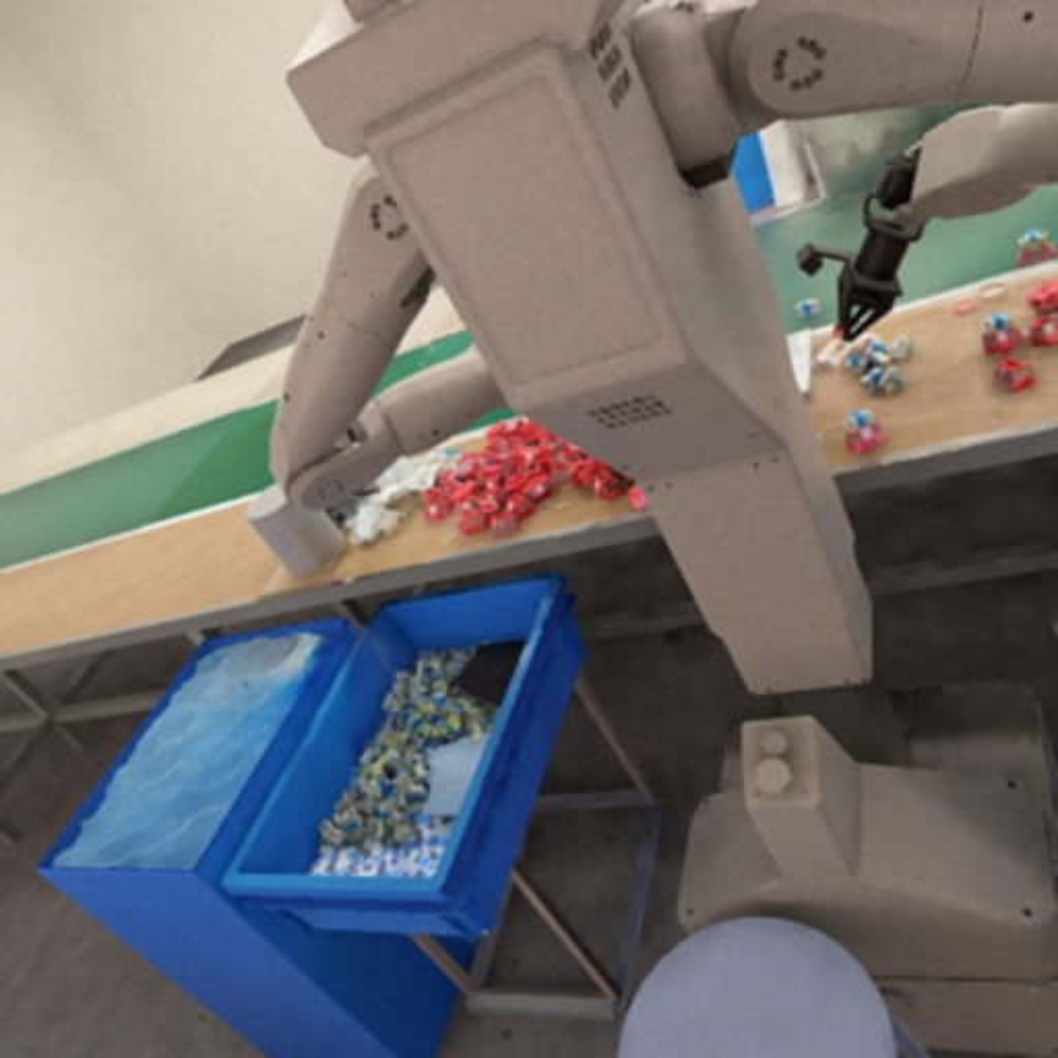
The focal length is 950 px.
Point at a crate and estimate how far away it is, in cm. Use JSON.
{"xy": [441, 873], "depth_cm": 122.9}
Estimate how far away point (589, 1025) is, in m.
1.666
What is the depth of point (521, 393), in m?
0.881
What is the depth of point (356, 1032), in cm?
164.5
